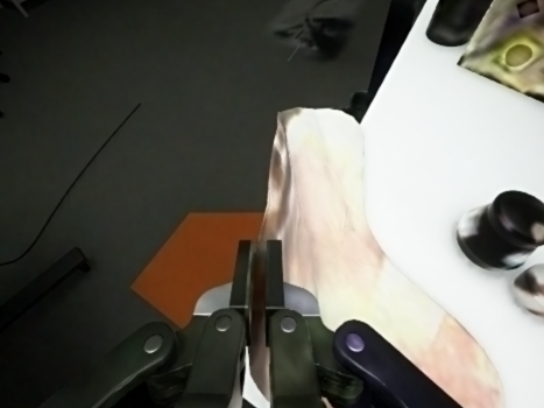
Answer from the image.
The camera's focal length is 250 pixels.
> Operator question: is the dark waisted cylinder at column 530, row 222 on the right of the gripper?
Yes
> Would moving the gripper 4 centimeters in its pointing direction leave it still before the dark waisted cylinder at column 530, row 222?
Yes
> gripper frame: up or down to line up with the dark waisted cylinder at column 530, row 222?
Down
